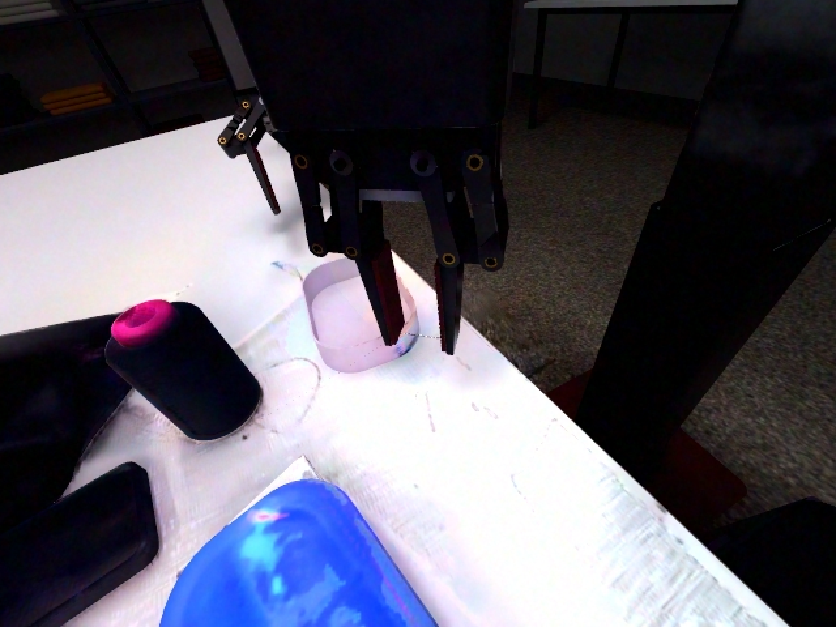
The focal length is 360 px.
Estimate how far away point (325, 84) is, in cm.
12.3
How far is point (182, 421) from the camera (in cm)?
25.4
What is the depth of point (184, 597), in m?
0.17
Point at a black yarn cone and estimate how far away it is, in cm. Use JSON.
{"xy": [154, 353], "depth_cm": 21.5}
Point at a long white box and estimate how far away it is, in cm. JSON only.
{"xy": [306, 468], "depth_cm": 20.4}
